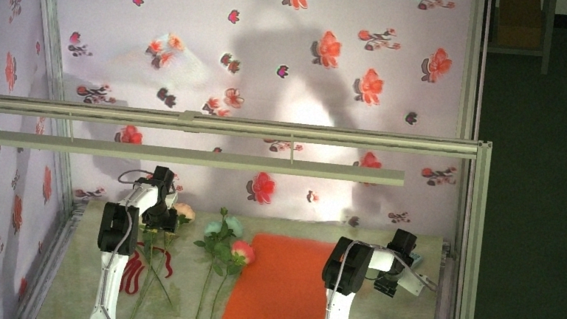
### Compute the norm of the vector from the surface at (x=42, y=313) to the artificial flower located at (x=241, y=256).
My estimate is 0.60 m.

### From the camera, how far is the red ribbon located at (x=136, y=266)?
Roughly 4.45 m from the viewpoint.

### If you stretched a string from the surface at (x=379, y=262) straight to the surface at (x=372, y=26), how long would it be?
roughly 0.71 m

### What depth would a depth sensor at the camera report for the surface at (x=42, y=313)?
Looks like 4.27 m.

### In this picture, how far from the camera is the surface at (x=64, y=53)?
Depth: 4.45 m.

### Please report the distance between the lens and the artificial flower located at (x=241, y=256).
Maybe 4.43 m.

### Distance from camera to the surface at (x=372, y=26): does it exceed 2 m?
Yes.

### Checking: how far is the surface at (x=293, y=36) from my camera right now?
The surface at (x=293, y=36) sits about 4.30 m away.

